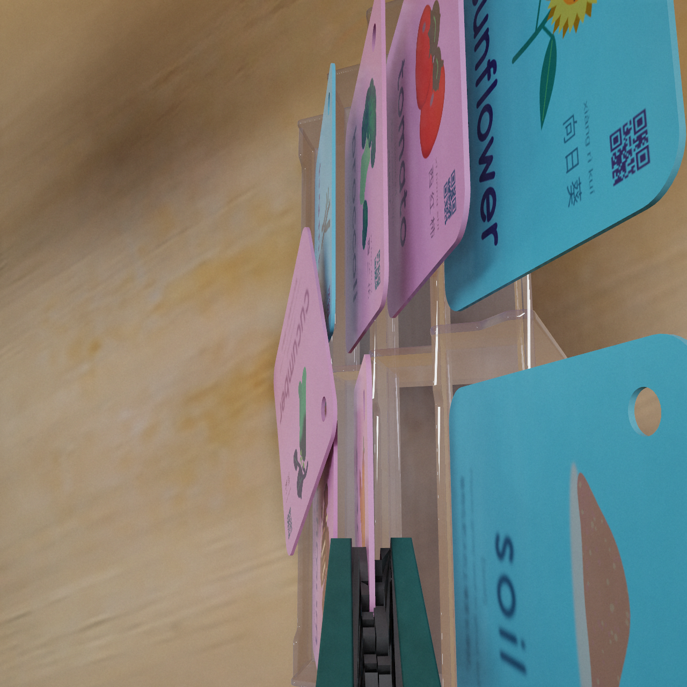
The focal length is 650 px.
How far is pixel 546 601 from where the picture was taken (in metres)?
0.109

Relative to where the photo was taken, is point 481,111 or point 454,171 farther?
point 481,111

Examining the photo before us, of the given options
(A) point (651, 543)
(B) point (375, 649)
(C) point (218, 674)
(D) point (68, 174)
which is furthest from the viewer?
(D) point (68, 174)

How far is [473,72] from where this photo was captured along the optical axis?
147mm

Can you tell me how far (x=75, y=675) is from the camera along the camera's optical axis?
282 mm

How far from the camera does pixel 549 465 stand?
0.359 feet

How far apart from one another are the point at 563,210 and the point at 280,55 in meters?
0.220

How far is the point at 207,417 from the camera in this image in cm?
27.5

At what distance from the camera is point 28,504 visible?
0.308 meters

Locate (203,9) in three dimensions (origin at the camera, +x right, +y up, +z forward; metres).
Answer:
(-0.067, 0.160, 0.313)

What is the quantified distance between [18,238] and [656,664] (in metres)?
0.345

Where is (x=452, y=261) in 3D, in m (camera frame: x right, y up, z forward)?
(0.026, 0.019, 0.155)

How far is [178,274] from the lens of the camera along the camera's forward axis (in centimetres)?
29.4

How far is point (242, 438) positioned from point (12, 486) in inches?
5.14

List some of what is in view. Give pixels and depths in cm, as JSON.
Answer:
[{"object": "pink cucumber flash card", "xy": [305, 352], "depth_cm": 20.1}, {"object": "pink carrot flash card", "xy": [365, 395], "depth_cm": 12.5}, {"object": "pink broccoli flash card", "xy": [360, 273], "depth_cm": 18.2}]

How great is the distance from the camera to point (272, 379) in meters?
0.265

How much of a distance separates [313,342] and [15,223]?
23.4 centimetres

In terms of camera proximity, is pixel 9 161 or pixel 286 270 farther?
pixel 9 161
